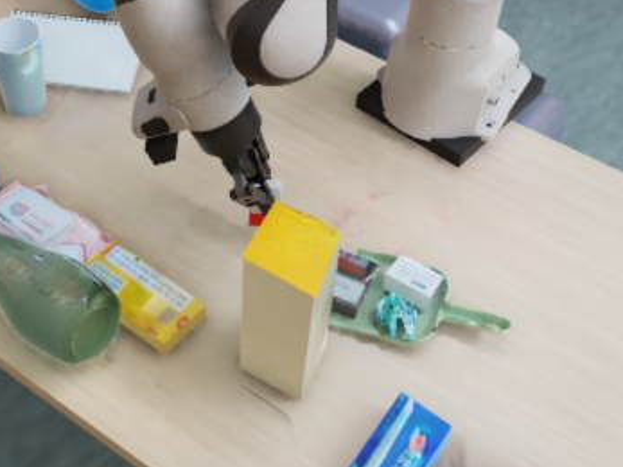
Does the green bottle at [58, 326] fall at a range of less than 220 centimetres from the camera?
yes

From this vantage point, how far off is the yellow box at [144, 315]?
113.3 centimetres

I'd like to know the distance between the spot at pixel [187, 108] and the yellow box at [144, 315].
24.9 centimetres

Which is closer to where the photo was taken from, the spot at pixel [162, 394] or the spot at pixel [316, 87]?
the spot at pixel [162, 394]

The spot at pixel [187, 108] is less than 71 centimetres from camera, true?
no

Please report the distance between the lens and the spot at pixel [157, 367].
111.7 centimetres

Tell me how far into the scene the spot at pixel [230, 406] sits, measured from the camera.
109.2 centimetres

